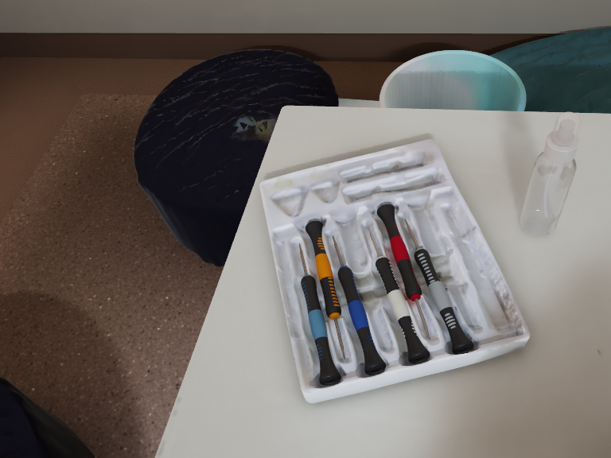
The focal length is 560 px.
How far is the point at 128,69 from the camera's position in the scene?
2000 mm

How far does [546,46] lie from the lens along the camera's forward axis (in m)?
1.46

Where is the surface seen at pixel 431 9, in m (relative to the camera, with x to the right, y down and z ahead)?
(0.367, -0.638, 1.644)

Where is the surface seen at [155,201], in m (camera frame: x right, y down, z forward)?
(-0.348, -0.064, 1.308)

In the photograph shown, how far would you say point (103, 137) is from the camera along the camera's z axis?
5.916ft

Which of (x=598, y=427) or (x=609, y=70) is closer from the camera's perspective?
(x=598, y=427)

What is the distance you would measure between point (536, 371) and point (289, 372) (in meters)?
0.20

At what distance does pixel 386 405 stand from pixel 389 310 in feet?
0.26

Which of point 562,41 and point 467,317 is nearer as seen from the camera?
point 467,317

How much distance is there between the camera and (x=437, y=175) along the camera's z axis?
0.55 m

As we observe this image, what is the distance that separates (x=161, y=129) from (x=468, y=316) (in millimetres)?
1067

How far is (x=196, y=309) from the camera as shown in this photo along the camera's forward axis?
1374 millimetres

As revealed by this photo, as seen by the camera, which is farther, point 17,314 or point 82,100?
point 82,100

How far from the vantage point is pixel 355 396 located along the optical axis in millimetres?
449

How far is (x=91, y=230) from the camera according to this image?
1576 millimetres

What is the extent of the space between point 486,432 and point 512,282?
133 mm

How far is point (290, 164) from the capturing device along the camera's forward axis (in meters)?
0.61

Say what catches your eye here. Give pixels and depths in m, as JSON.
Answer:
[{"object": "clear spray bottle", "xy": [552, 185], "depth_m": 0.451}, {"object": "black dark blue screwdriver", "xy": [370, 368], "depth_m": 0.439}, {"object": "black light blue screwdriver", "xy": [326, 372], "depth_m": 0.441}]
